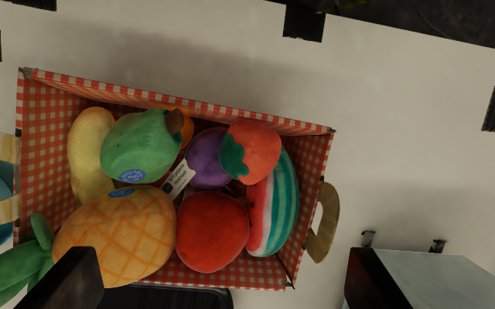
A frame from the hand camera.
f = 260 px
Input: To get the green plush fruit at pixel (136, 134) straight ahead of the gripper, up or down in its camera view?
Output: up
Input: If we only count the gripper's forward direction, how far is the surface at (255, 142) from the fingertips? A rough figure will do.
Output: 12cm
Input: how much distance between gripper fingers and the light red plush fruit at pixel (263, 145)
A rough figure will do.
Output: 12cm
Input: Please say distance from gripper finger tip until the red plush fruit at pixel (205, 229). A rough figure will do.
Output: 14cm
Input: To grab the green plush fruit at pixel (136, 134), do I steer left or right?
Output: left
Input: To point the jaws dead-on at the surface at (391, 50), how much should they move horizontally and vertically in the gripper frame? A rough figure will do.
Output: right: 20cm, then up: 8cm
Input: The surface at (255, 142), relative to the gripper: left side or right side?
Output: right
